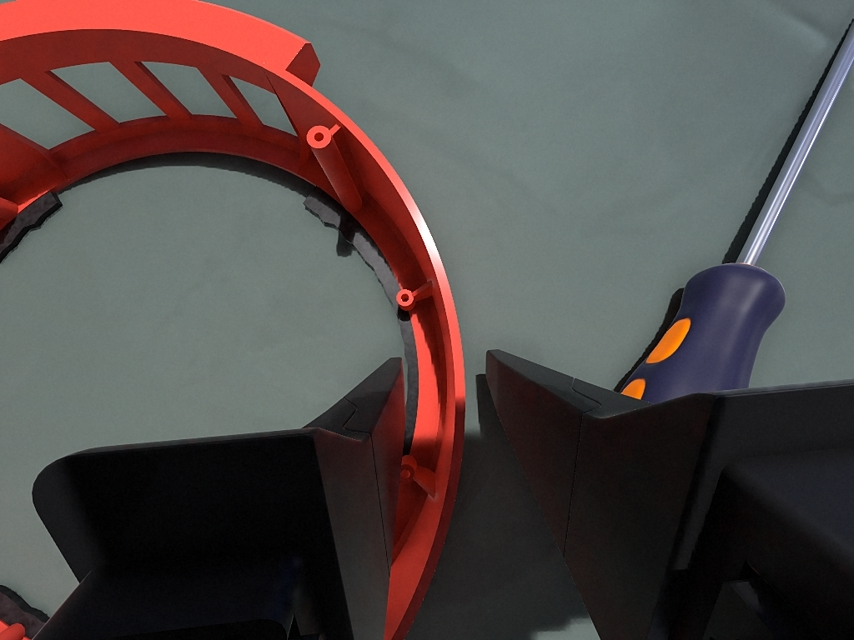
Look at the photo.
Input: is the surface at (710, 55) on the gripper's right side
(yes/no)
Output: Yes
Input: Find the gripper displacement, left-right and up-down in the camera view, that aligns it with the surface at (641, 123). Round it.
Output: 9cm right and 9cm up, then it's aligned.
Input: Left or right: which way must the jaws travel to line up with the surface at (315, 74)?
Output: Going by the photo, left.
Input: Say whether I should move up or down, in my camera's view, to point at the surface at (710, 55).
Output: Shift up.
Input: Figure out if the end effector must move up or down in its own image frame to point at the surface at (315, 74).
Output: Looks like up.
